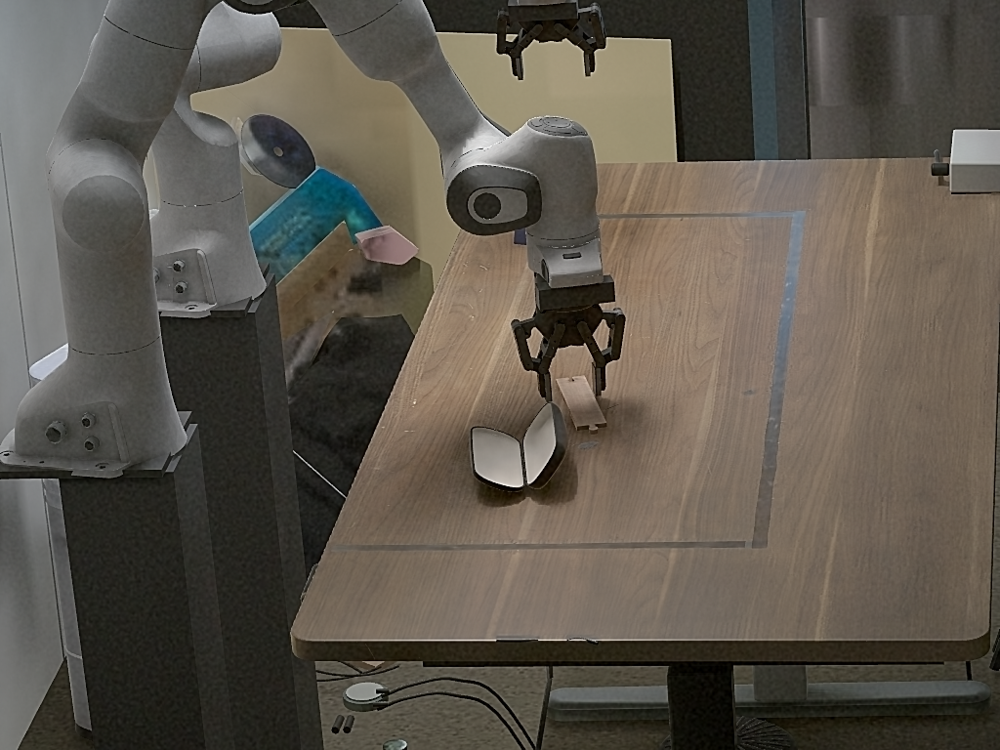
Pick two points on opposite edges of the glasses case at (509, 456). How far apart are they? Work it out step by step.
Real size ≈ 11.6 cm
Endpoints: (471, 469), (568, 437)
Size in the image = √((568 − 471)² + (469 − 437)²) = 102 px
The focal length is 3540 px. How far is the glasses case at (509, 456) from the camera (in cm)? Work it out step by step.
Depth = focal length × real size / size in the image = 3540 × 11.6 / 102 = 402.6 cm
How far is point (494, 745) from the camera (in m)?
5.30
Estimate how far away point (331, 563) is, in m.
3.90
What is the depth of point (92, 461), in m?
4.17
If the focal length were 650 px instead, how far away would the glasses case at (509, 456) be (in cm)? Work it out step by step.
Depth = focal length × real size / size in the image = 650 × 11.6 / 102 = 73.9 cm
